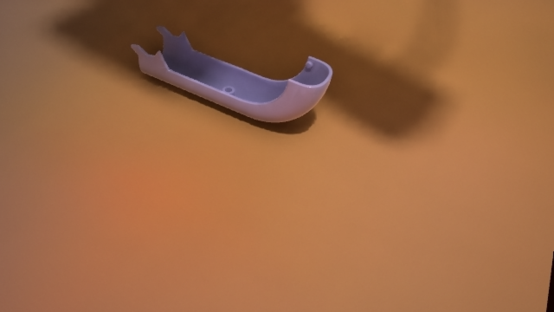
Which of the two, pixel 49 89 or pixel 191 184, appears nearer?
pixel 191 184

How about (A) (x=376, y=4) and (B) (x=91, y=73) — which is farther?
(A) (x=376, y=4)

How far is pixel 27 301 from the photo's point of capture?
0.486 ft

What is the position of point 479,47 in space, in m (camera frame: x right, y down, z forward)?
(0.091, -0.049, 0.261)

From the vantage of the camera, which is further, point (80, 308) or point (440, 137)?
point (440, 137)

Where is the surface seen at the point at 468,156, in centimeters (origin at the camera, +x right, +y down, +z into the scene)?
(6.8, 0.0, 20.6)

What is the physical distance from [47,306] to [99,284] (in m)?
0.01

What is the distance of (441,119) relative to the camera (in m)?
0.22

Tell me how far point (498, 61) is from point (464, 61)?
1.6 cm

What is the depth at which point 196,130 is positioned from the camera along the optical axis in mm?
202

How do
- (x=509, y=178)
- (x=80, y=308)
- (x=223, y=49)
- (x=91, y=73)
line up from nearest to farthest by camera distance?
1. (x=80, y=308)
2. (x=509, y=178)
3. (x=91, y=73)
4. (x=223, y=49)

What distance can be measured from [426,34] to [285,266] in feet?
0.49

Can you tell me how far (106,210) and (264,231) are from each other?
4.8cm

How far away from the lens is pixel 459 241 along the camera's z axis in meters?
0.18

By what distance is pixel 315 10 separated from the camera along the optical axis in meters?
0.27

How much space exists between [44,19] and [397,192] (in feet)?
0.53

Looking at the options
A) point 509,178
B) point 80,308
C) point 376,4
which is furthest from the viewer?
point 376,4

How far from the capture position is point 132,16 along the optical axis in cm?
25.2

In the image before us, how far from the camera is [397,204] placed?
0.19 metres

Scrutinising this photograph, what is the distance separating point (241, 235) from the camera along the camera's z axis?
17.0 centimetres

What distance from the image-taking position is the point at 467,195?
19.2 cm

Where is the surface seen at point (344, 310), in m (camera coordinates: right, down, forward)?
(0.018, 0.041, 0.155)

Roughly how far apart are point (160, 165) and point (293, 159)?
4.4cm
